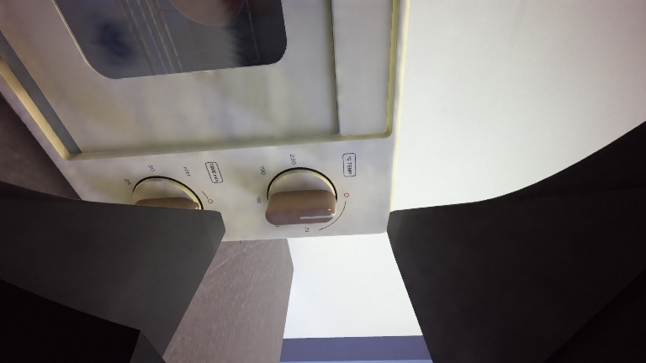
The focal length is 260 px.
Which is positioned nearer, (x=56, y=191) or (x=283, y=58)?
(x=283, y=58)

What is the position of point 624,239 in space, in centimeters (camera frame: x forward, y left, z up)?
(2.8, -3.3, -0.6)

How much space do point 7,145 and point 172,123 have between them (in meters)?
0.095

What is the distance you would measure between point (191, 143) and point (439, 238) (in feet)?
0.394

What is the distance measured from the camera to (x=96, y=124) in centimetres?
12.5

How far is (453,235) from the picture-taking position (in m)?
0.061

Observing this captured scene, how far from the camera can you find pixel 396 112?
0.113 meters

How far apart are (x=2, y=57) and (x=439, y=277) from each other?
7.44 inches

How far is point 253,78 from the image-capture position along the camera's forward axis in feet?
0.366

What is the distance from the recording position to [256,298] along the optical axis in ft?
1.616

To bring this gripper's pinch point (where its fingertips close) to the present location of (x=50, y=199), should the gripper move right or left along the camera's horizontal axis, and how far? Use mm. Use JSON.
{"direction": "left", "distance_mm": 41}

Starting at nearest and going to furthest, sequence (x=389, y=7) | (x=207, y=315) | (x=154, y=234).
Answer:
(x=154, y=234) → (x=389, y=7) → (x=207, y=315)

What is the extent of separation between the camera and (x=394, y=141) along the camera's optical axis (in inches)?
4.77

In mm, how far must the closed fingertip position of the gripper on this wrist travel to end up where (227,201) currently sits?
53

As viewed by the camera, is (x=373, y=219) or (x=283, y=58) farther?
(x=373, y=219)

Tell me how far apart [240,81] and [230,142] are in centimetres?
3.3

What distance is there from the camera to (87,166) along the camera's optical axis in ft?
0.434

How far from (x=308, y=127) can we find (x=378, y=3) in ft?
0.184

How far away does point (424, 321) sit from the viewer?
0.079 metres

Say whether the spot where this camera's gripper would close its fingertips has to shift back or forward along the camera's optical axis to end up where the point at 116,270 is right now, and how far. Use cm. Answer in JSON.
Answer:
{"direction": "back", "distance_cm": 5.7}

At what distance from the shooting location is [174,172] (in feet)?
0.437

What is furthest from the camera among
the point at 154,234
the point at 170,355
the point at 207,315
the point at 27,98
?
the point at 207,315

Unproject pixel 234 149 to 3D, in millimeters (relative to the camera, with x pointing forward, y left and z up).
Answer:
(125, 43, 15)

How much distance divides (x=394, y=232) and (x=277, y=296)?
616mm

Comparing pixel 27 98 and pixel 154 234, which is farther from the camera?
pixel 27 98

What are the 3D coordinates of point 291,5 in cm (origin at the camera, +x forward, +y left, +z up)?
(9.7, 1.2, 6.7)

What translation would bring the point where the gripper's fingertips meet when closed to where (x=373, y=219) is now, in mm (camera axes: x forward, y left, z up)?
(32, -36, -5)
